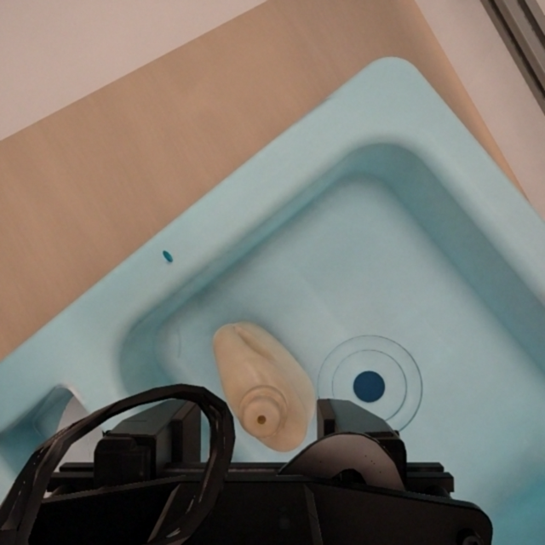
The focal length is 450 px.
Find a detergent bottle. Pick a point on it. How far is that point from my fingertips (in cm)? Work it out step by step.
Where the fingertips would meet: pixel (258, 431), depth: about 15.5 cm
Detergent bottle: pixel (245, 372), depth: about 17.8 cm
Forward = object depth - fingertip depth = 17.8 - 15.5 = 2.3 cm
Right of the fingertips: about -0.6 cm
Down from the fingertips: about -1.5 cm
Total distance = sqrt(forward^2 + right^2 + down^2) = sqrt(2.3^2 + (-0.6)^2 + (-1.5)^2) = 2.8 cm
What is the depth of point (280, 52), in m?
0.31
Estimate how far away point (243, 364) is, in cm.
18.1
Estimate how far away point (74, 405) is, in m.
0.22
